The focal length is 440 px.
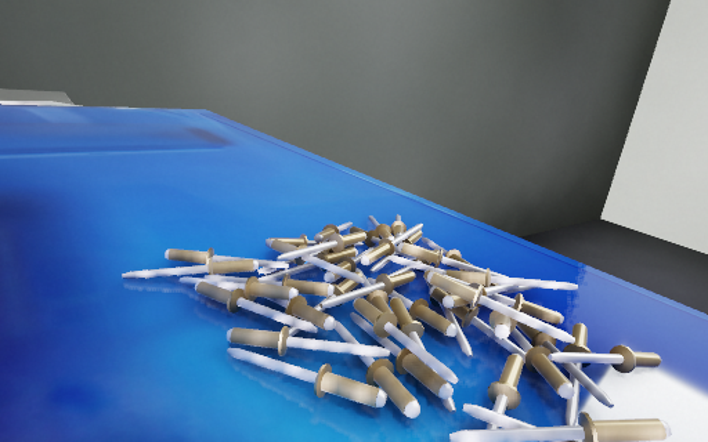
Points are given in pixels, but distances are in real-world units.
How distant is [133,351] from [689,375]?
151 millimetres

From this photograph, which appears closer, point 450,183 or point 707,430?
point 707,430

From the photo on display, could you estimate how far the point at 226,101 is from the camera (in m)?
1.241

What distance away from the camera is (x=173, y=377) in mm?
101

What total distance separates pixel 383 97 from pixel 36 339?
5.062ft

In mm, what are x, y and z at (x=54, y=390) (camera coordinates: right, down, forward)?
(-64, 36, 93)

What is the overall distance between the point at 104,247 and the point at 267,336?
0.281 feet

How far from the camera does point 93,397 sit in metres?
0.093

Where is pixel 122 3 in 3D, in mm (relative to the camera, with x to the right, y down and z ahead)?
(-544, -511, 1023)

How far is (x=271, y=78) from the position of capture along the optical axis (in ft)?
4.254

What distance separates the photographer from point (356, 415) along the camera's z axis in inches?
3.78

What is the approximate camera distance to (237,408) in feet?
0.309

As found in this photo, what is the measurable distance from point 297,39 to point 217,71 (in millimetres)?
266

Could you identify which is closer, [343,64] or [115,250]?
[115,250]

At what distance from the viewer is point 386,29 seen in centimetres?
147.4

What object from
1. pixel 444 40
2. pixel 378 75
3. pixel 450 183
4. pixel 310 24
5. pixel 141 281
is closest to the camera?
pixel 141 281

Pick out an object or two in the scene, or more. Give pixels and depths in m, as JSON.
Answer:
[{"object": "loose rivet", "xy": [303, 312], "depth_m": 0.119}]

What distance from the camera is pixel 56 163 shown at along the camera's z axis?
0.817ft
